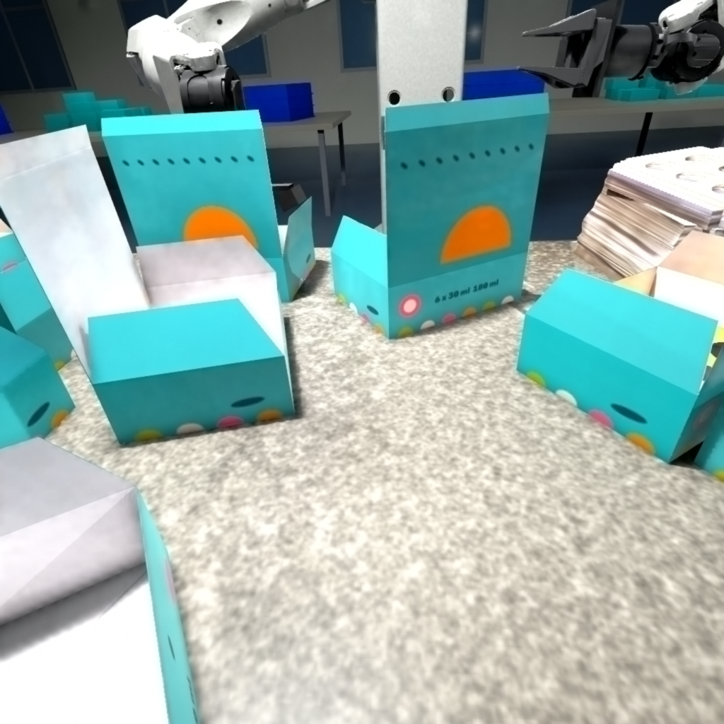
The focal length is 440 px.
Looking through the camera, pixel (x=84, y=135) is about 0.41 m away.
Between the white holed insert at (x=717, y=152) and pixel (x=118, y=359), the one that lies farther from the camera is the white holed insert at (x=717, y=152).
The teal box at (x=78, y=249) has a depth from the camera of 0.36 m.
The camera is separated from pixel (x=92, y=394) by 0.44 m.
Checking pixel (x=168, y=595) against pixel (x=44, y=211), the one with less depth is pixel (x=168, y=595).
The z-distance from the camera to pixel (x=32, y=215) is 0.30 m.
In this image, the depth of pixel (x=114, y=293) is roughly 0.42 m.
